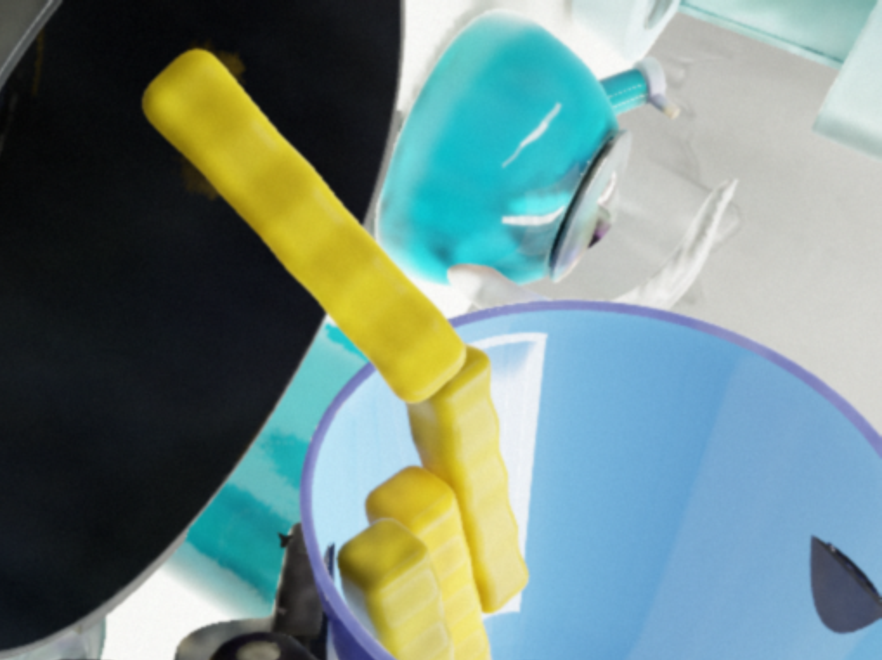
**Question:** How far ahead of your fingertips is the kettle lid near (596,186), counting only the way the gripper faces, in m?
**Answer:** Roughly 0.285 m ahead of the tips.

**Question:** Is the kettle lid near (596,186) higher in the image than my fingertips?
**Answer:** Yes.

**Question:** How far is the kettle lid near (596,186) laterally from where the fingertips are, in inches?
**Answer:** I'd say 2.5 in to the right.

